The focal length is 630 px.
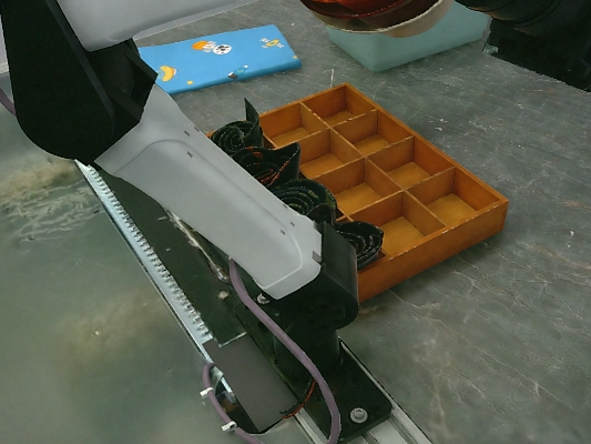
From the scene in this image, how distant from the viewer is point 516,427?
1.960 feet

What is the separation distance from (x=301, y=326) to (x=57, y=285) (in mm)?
359

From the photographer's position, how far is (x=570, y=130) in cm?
94.5

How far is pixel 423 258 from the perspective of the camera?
28.99 inches

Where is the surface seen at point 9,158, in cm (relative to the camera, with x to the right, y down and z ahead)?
(-44.1, -9.8, 98.1)

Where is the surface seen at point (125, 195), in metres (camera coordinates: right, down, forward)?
(-0.238, -0.037, 0.890)

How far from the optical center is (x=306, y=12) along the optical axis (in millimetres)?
1316

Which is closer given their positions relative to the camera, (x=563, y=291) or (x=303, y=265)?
(x=303, y=265)

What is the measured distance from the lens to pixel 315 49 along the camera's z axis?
1192mm

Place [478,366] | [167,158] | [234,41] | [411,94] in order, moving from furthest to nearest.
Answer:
[234,41], [411,94], [478,366], [167,158]

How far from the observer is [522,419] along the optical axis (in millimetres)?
604

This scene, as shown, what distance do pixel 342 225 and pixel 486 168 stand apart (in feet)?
0.944

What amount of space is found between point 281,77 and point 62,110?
29.16 inches

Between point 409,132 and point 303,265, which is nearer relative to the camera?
point 303,265

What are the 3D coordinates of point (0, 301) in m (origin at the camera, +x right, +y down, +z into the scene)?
(-0.351, 0.094, 0.757)

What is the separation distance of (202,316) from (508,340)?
335mm

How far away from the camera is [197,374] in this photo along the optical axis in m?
0.660

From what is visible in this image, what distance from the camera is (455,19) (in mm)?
1106

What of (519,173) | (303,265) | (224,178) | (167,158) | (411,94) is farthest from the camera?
(411,94)

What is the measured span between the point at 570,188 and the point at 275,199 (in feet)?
1.628

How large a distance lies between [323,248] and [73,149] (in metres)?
0.222

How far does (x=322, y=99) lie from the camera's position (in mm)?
979

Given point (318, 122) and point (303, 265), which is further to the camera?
point (318, 122)
